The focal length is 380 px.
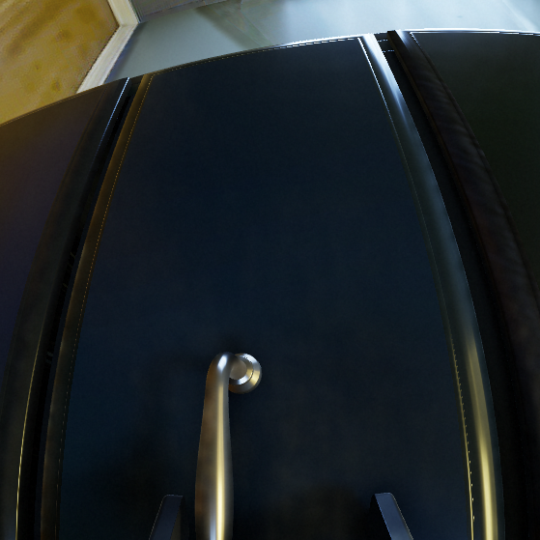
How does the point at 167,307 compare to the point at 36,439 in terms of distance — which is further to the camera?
the point at 36,439

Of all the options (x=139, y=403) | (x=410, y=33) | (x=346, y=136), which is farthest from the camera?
(x=410, y=33)

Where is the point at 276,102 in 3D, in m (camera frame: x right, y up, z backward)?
(0.004, 0.104, -0.222)

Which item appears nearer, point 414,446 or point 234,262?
point 414,446

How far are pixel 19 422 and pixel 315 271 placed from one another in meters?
0.164

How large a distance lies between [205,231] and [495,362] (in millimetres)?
146

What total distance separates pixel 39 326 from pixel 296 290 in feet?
0.456

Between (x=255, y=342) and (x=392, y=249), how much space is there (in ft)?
0.231

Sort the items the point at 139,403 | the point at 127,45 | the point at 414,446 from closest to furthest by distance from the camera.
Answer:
the point at 414,446 → the point at 139,403 → the point at 127,45

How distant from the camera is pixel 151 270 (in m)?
0.179

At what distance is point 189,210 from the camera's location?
0.193 m

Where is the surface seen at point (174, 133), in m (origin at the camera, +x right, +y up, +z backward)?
(-0.061, 0.086, -0.227)

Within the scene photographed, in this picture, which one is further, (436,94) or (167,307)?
(436,94)

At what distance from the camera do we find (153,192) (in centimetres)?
20.5

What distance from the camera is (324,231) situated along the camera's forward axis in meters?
0.171

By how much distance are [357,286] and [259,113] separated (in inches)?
5.07

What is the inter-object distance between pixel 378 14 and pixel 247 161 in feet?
4.596

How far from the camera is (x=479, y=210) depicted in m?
0.161

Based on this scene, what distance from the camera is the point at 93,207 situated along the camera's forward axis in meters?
0.229

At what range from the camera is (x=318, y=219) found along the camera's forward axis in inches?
6.88

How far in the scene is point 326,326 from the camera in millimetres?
150

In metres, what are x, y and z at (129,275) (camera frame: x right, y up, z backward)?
(-0.069, -0.003, -0.180)

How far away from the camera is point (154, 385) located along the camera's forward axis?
0.495 feet
